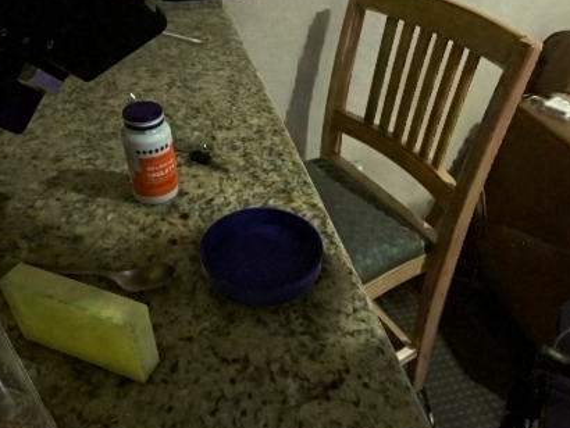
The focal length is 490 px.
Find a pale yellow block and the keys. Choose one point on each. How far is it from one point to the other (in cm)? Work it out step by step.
Pale yellow block: at (88, 330), depth ≈ 35.2 cm
Keys: at (196, 153), depth ≈ 61.2 cm
Gap across the image ≈ 15.8 cm
Depth gap = 61.2 - 35.2 = 26.0 cm
Straight-line distance = sqrt(gap across the image^2 + depth gap^2) = sqrt(15.8^2 + 26.0^2) = 30.4 cm
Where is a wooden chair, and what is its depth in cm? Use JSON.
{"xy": [378, 260], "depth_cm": 97.8}
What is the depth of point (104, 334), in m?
0.347
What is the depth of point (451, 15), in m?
0.932
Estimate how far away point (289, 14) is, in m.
1.181
